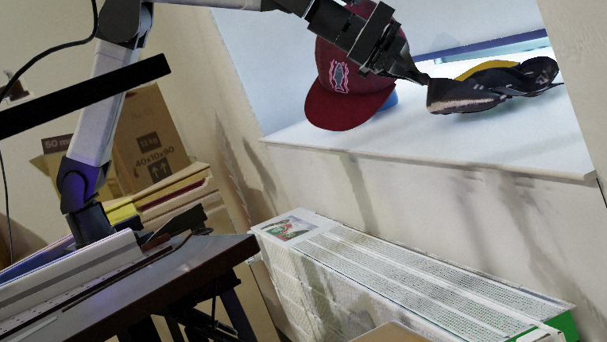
How far does the spot at (423,10) sit from the black cap @ (460,94) in m? No need to be exact.
0.6 metres
what is distance of the spot at (64,200) to the camera
Give it in m. No need to be exact.
1.3 metres
Can you measure the spot at (103,232) to the spot at (165,324) in m? No need to be exact.
0.9 metres
